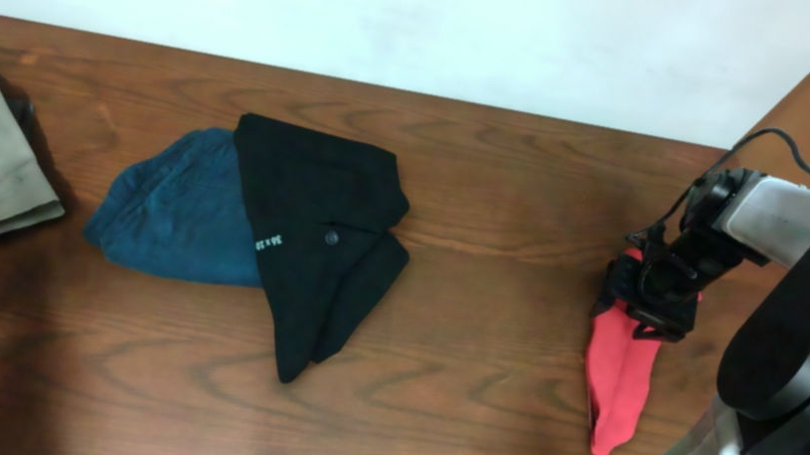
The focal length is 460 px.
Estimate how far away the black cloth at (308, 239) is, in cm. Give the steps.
Actual size ~ 17.9 cm
Opposite edges: (255, 250), (399, 221)
Size in pixels = sqrt((399 - 255)**2 + (250 - 221)**2) = 147 px
Distance from the camera = focal length * actual size / size in pixels = 460 * 17.9 / 147 = 56.0 cm
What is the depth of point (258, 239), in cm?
53.2
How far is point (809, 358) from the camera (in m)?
0.19
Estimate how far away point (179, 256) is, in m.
0.56
